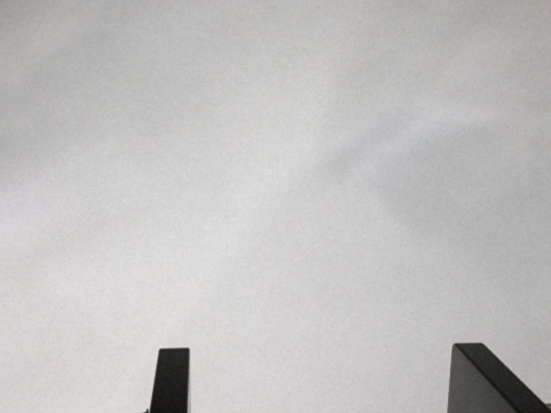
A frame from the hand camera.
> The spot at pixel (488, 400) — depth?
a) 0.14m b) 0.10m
a)
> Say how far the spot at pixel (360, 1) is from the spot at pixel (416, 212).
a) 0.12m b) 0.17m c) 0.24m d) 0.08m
a)
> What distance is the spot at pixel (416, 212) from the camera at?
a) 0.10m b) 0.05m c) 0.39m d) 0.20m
c)
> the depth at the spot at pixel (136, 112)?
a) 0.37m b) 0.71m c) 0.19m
a)
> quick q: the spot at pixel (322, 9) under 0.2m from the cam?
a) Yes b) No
b)
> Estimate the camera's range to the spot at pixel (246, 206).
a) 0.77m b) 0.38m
b)
